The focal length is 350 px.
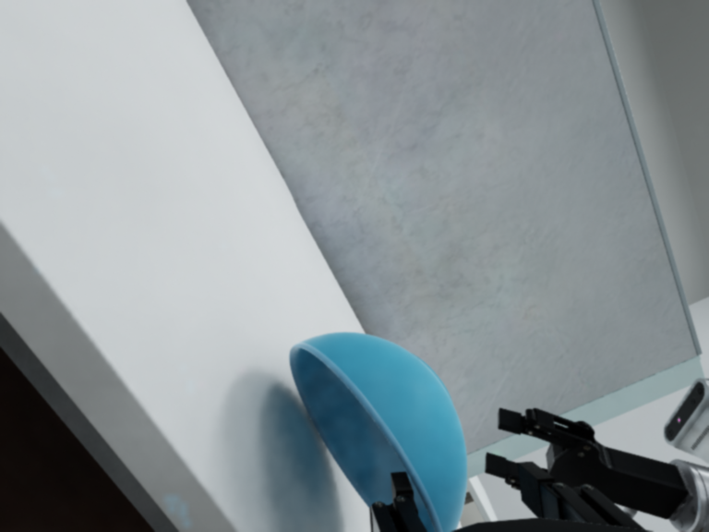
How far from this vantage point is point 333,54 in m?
0.665

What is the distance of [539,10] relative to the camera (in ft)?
2.143

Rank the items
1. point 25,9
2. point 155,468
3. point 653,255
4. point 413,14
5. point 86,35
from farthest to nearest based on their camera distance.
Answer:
point 653,255 > point 413,14 > point 86,35 > point 25,9 > point 155,468

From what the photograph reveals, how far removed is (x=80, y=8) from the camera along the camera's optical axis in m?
0.253

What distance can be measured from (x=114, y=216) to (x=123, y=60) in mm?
176

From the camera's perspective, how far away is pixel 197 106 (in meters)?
0.400

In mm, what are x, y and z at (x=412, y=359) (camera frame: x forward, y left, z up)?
(213, -35, -56)

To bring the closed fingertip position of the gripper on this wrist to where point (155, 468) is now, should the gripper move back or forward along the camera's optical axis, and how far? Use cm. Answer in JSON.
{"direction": "back", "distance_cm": 2.3}

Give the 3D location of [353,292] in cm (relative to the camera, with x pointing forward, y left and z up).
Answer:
(78.0, 0.3, -5.8)

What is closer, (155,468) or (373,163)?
(155,468)

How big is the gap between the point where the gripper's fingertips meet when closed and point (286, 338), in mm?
195

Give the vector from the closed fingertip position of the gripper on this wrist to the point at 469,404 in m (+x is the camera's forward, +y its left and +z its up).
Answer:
(0.677, -0.222, -0.222)

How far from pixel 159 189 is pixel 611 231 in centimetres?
85.6

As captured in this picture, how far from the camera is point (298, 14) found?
0.648m

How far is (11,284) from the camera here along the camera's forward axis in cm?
13.2

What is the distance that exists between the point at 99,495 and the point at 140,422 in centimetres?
99.4

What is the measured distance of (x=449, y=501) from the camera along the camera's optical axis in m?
0.172

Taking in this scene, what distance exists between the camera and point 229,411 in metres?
0.197

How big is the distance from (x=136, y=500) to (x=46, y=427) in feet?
0.949

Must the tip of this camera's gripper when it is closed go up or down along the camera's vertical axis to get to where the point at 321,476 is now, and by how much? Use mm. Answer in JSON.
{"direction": "down", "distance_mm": 46}

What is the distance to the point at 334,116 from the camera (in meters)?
0.692

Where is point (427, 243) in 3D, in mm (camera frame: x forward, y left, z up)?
(756, -157, 48)

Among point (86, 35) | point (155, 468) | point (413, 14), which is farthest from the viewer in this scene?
point (413, 14)

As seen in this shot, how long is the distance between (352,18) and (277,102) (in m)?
0.203

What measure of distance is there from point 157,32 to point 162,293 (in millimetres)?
357

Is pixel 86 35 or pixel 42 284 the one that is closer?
pixel 42 284
